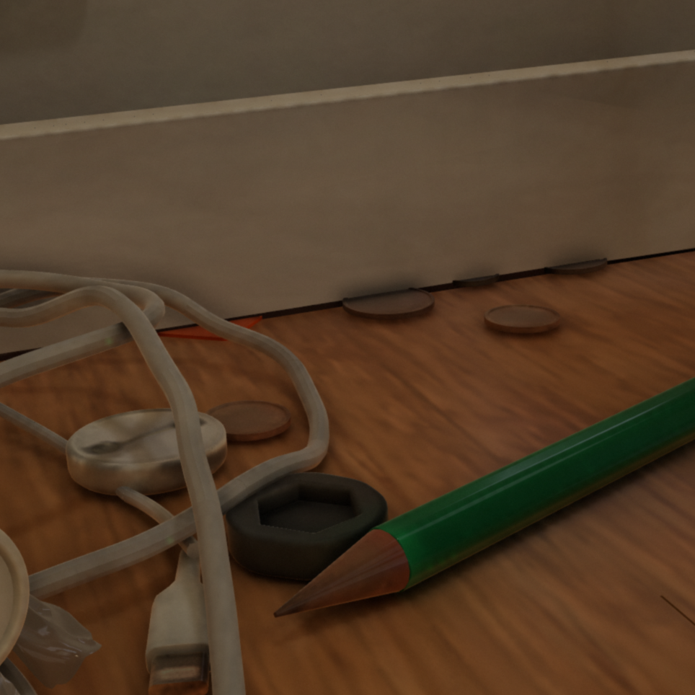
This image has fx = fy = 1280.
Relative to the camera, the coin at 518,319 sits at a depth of 32.7 cm.
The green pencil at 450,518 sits 20.7 cm from the camera.
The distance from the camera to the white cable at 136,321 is 22.6 cm.
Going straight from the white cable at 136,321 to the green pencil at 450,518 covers 6.5 cm.
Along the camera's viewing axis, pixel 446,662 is 18.6 cm out.
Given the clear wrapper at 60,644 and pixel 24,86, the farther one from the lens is pixel 24,86.
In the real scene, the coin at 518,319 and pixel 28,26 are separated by 14.4 cm, point to point.
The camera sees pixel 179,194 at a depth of 32.7 cm.
